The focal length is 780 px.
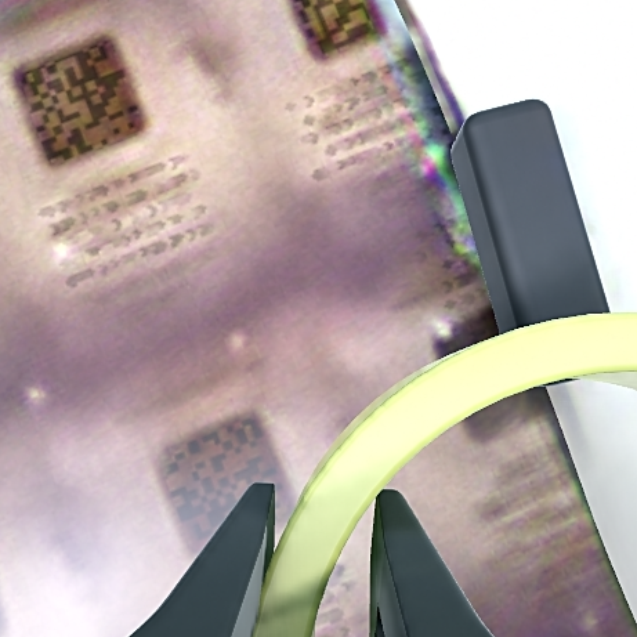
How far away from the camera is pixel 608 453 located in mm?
170

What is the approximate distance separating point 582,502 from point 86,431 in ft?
0.36

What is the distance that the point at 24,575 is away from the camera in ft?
0.56

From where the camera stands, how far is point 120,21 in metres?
0.18

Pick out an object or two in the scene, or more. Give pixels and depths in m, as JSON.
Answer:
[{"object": "yellow-green tape roll", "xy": [299, 564], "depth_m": 0.089}, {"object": "small black block", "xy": [507, 167], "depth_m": 0.154}]

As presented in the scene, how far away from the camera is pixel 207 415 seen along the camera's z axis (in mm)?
173

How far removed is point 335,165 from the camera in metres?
0.18

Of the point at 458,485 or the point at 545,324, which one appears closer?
the point at 545,324

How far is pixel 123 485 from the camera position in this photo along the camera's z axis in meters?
0.17

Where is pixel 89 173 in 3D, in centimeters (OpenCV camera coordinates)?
(-5.2, -3.3, 17.8)

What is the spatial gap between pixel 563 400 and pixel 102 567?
0.11 meters

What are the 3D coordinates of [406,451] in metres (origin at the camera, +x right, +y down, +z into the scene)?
(0.010, 0.015, 0.090)

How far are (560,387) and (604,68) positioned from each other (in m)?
0.07

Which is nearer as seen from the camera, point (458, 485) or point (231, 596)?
point (231, 596)

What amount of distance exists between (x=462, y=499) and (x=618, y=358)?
0.288 ft

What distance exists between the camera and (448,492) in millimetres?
171

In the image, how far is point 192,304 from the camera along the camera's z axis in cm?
17.5
